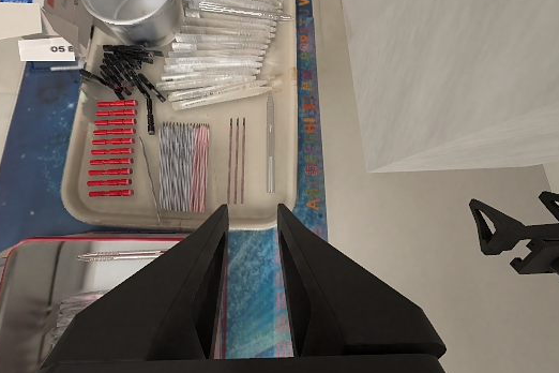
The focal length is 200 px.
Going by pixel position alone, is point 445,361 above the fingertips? No.
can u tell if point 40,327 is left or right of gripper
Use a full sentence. To reach point 40,327, the hand has to go left.
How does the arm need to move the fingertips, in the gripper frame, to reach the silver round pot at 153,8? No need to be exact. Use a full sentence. Using the gripper's own axes, the move from the fingertips to the silver round pot is 14 centimeters left, 13 centimeters up and 28 centimeters forward.
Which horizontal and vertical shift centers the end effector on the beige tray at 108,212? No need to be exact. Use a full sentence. Lining the jaws up with the beige tray at 108,212 requires a translation of 16 centimeters left and 8 centimeters down.
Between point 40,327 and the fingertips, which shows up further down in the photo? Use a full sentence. Point 40,327 is further down in the photo.
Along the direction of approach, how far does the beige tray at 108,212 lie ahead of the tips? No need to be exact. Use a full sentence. Along where the gripper points, the separation between its tips and the beige tray at 108,212 is 9 centimeters.
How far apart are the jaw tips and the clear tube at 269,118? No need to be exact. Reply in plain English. Straight-line range from the fingertips to the clear tube at 269,118: 16 centimeters.
